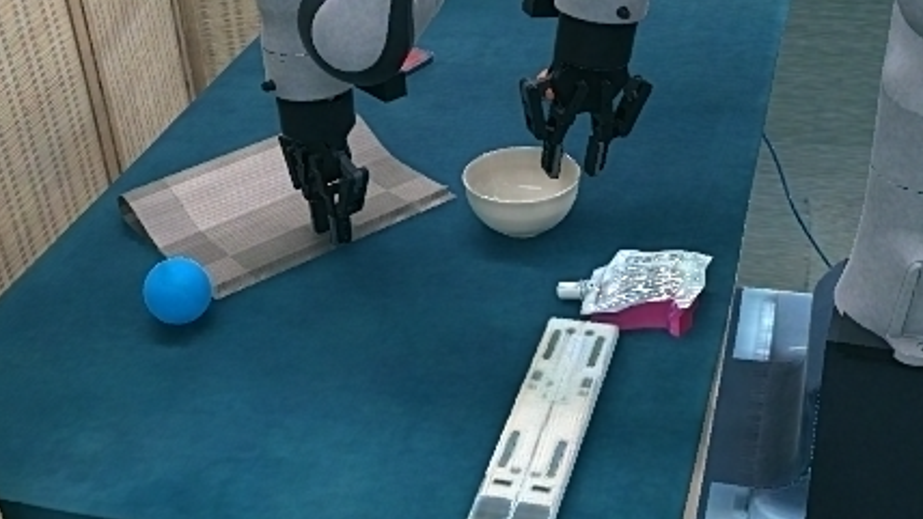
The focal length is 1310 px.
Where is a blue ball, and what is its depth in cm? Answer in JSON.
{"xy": [164, 298], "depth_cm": 121.4}
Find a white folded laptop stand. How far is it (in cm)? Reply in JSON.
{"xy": [533, 438], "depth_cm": 103.6}
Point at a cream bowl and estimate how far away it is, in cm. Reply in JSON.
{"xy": [531, 203], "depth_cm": 126.4}
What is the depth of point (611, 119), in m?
1.291
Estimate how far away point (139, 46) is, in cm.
223.8
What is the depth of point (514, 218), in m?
1.278
